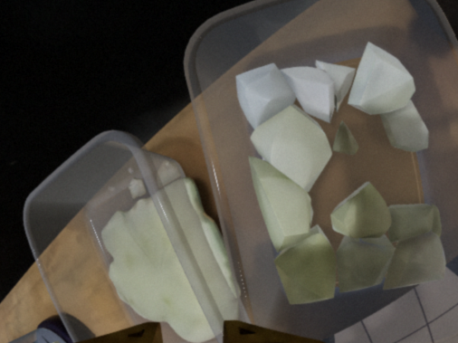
the white faceted chunk located at column 385, row 91 horizontal side vs hand: right
Vertical end effector aim correction toward the pale faceted chunk located at column 275, row 141 (wrist cam): up
the white faceted chunk located at column 385, row 91 forward offset from fingertips along the gripper's axis: 4.8 cm
the pale faceted chunk located at column 275, row 141 side relative to gripper (left/right): right
the spot at pixel column 394, row 88 lateral offset from the jaws: 10.3 cm right
gripper line-up move for the spot at pixel column 429, row 260: 12.2 cm right, 0.8 cm up
camera range to the pale faceted chunk located at column 275, row 141: 12.6 cm
TCP correction for the spot at pixel column 90, row 50: 4.7 cm left, 10.3 cm up
